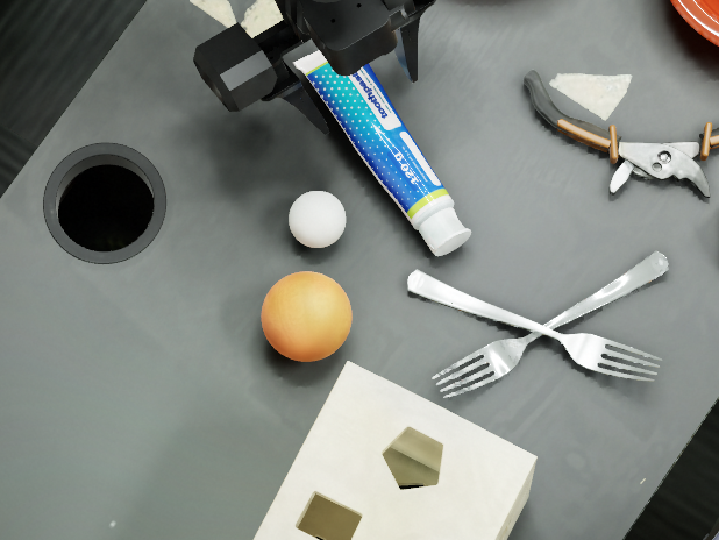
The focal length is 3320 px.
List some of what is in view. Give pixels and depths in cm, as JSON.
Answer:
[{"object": "orange ball", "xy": [291, 311], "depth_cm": 226.0}, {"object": "silver cutlery", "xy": [647, 270], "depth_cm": 232.1}, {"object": "toothpaste tube", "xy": [420, 205], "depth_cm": 230.6}, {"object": "fork", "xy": [584, 356], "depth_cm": 230.4}, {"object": "white ball", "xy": [322, 228], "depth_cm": 229.8}, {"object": "wooden shape sorter cube", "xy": [346, 474], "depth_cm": 215.1}]

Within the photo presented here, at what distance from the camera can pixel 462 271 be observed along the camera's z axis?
2.328 m

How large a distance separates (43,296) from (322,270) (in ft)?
0.646

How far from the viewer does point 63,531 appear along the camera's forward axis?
2283 millimetres

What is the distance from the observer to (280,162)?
234.8 cm

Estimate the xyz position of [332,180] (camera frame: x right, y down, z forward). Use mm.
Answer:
(-19, -63, 2345)

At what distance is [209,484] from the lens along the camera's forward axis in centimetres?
229.1

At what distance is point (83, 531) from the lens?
228.3 centimetres

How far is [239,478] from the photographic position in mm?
2292

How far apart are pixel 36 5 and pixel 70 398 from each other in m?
0.920

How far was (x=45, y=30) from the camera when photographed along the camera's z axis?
10.324 ft

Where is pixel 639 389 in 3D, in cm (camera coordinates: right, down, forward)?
(19.4, 8.3, 230.7)

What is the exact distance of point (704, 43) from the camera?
2.369 m

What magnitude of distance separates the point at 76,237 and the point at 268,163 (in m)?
0.175

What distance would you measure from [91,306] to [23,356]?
59 millimetres
